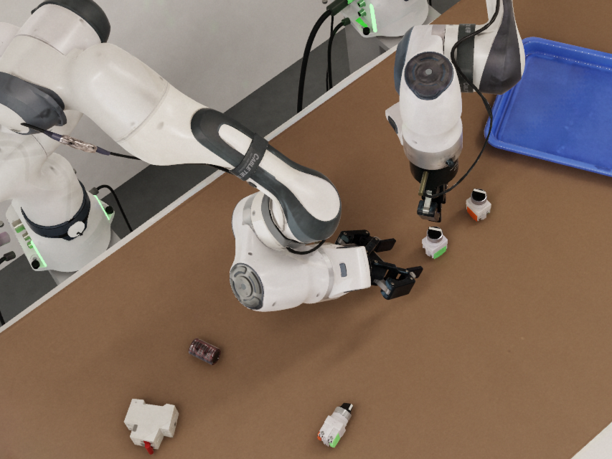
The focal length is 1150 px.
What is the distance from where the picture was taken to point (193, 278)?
2.015 m

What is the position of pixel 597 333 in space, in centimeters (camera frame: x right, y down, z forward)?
(47.6, 17.0, 188.4)

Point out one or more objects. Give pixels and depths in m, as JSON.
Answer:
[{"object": "white stepped block", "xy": [153, 431], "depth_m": 1.836}, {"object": "white switch", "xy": [334, 422], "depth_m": 1.813}]

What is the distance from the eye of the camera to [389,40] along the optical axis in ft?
7.875

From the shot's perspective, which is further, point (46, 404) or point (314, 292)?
point (46, 404)

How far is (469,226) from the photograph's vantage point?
201.1 cm

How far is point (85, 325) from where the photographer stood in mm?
1989

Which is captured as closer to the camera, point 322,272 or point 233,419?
point 322,272

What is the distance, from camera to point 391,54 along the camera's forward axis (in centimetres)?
222.4

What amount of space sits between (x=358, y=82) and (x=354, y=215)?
0.296 metres

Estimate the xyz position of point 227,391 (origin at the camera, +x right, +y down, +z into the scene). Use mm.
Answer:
(-129, 267, 1898)

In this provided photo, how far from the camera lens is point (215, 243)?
2047 millimetres

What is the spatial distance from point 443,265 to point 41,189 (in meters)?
0.692

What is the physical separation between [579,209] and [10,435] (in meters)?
1.037

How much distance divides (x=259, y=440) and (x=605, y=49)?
990 millimetres

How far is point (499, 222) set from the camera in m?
2.009

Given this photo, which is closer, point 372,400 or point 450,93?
point 450,93

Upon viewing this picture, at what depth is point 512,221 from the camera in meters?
2.008
